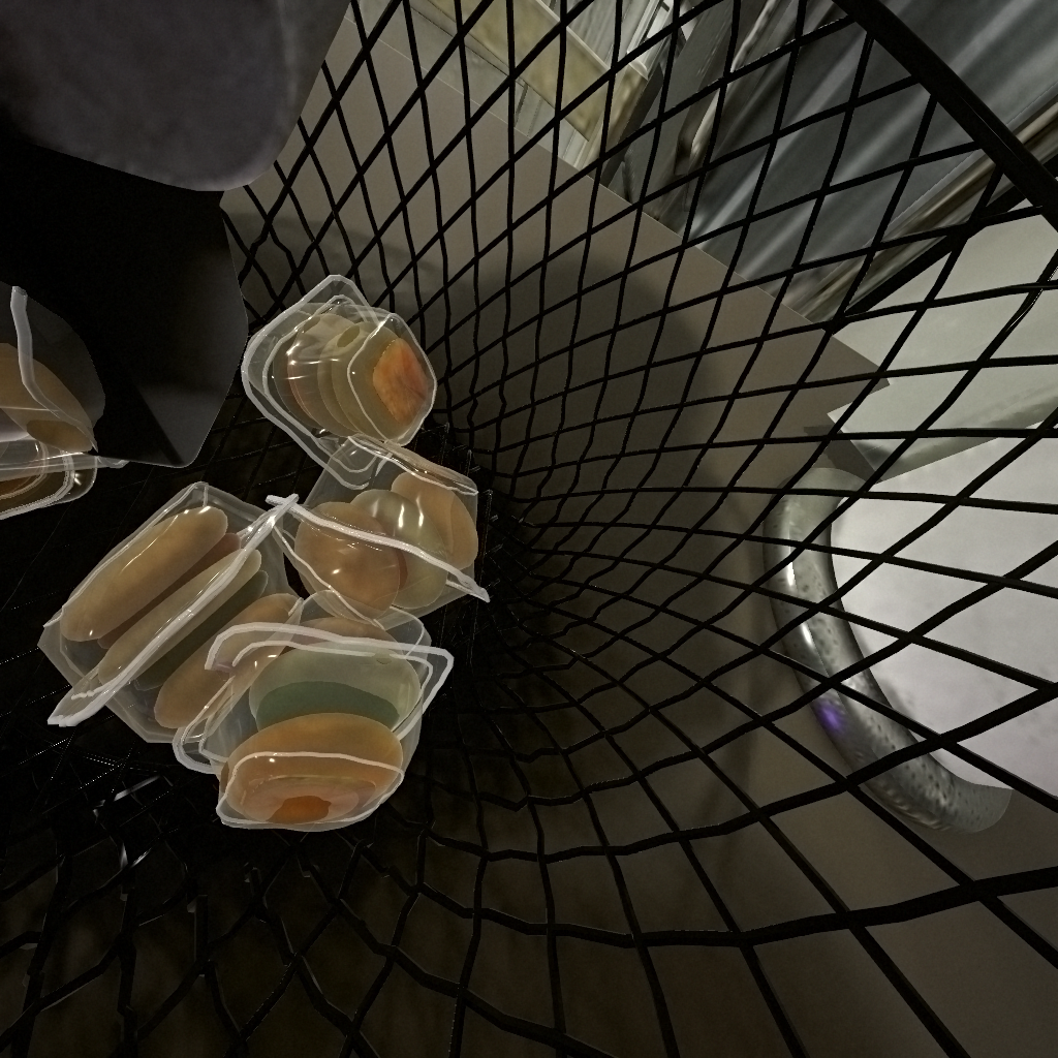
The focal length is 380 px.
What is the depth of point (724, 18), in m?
0.626
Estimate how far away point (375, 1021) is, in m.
0.071
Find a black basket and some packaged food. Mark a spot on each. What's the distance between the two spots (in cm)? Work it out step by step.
Black basket: pixel (1009, 159), depth ~ 5.0 cm
Packaged food: pixel (353, 546), depth ~ 6.6 cm
Difference in the image plane ~ 10.8 cm
Depth difference = 6.6 - 5.0 = 1.6 cm
Distance = sqrt(difference in the image plane**2 + depth difference**2) = sqrt(10.8**2 + 1.6**2) = 10.9 cm
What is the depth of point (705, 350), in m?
0.078
